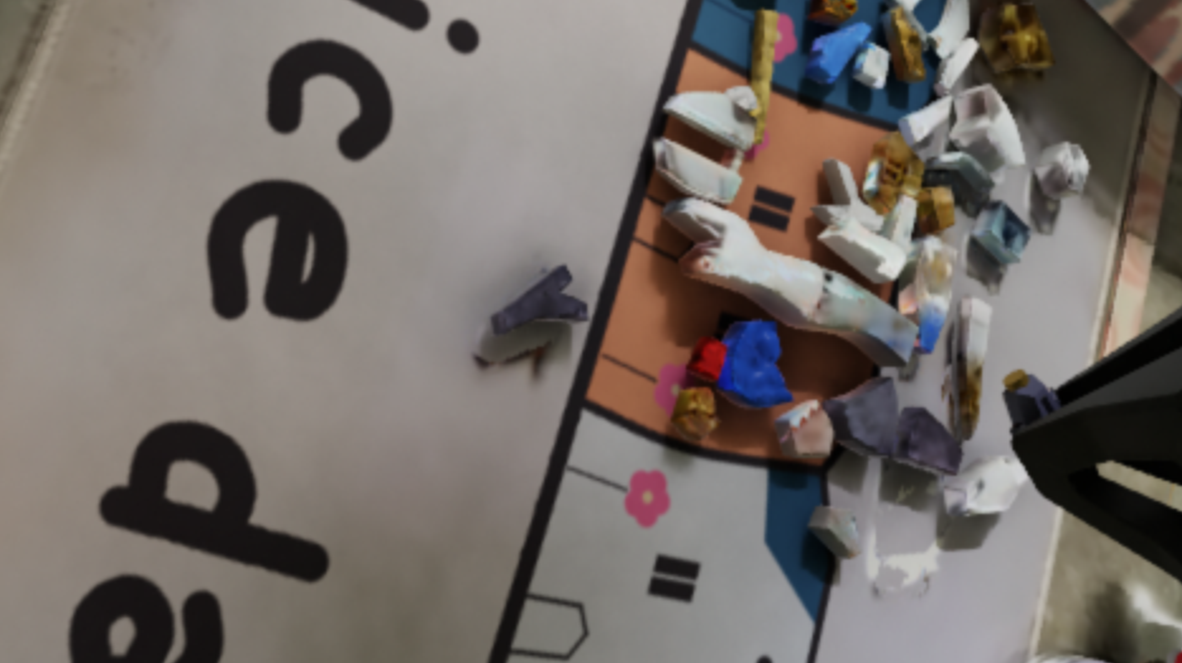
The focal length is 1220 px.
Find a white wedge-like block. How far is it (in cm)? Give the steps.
Location: (677, 158)
Edge pixels: (655, 165), (741, 177)
Apparent size = sqrt((741 - 655)**2 + (177 - 165)**2) = 87 px
True size ~ 2.2 cm
Depth = focal length * true size / apparent size = 1220 * 2.2 / 87 = 30.9 cm
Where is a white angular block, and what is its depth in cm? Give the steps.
Location: (877, 259)
Edge pixels: (828, 225), (900, 273)
Apparent size = sqrt((900 - 828)**2 + (273 - 225)**2) = 87 px
True size ~ 2.3 cm
Depth = focal length * true size / apparent size = 1220 * 2.3 / 87 = 32.3 cm
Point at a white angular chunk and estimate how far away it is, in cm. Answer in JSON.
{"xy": [985, 497], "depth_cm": 33.4}
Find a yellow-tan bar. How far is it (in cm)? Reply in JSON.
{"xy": [763, 39], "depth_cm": 30.8}
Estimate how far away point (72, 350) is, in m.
0.224
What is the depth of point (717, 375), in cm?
29.2
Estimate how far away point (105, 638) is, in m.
0.224
